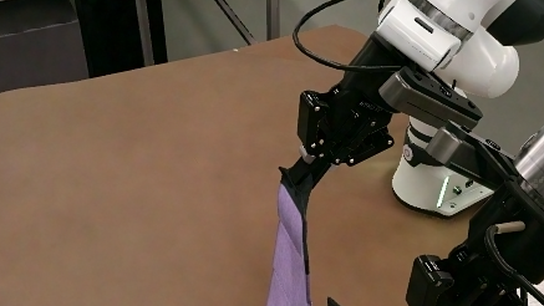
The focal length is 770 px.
> distance camera pixel (x=275, y=264)
Reply in plain English.
I'd say 0.960m.
> Depth of pixel (x=305, y=190) from the viewer? Reply in plain English.
That's 0.830m.
> How much farther away does pixel (x=208, y=60) sit than pixel (x=432, y=123)? Reply in plain English.
It's 1.266m deeper.
> In this picture, how far from the camera is pixel (x=315, y=95)? Reply in plain English.
The depth is 0.785m.
> Range to pixel (x=95, y=205)? Reply in plain English.
1.592m, roughly.
> depth from camera for pixel (x=76, y=100)
Reply in plain English.
About 1.857m.
> Judging from the image, how far is pixel (x=208, y=60) from pixel (x=315, y=95)? Reply in plain English.
Straight line: 1.245m.
